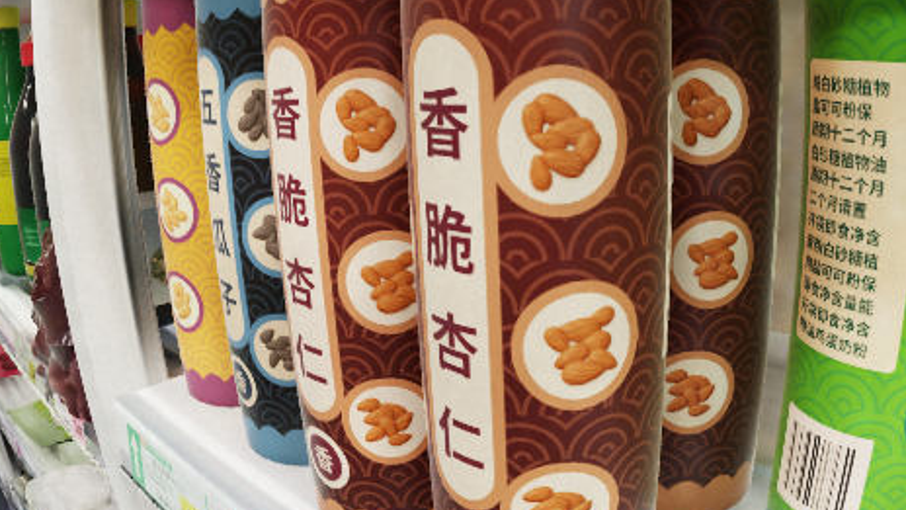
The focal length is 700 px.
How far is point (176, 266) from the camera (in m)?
0.313
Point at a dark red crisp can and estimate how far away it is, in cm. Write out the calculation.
Location: (528, 503)
Opposite edges: (414, 258), (669, 249)
Apparent span = √((669 - 414)² + (258 - 249)²) = 255 px
True span ≈ 6.1 cm
Distance = focal length · true span / apparent span = 700 · 6.1 / 255 = 16.7 cm
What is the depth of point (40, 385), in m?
0.445
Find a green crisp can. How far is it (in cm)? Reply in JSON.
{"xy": [889, 241], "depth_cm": 15.8}
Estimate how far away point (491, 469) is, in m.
0.163
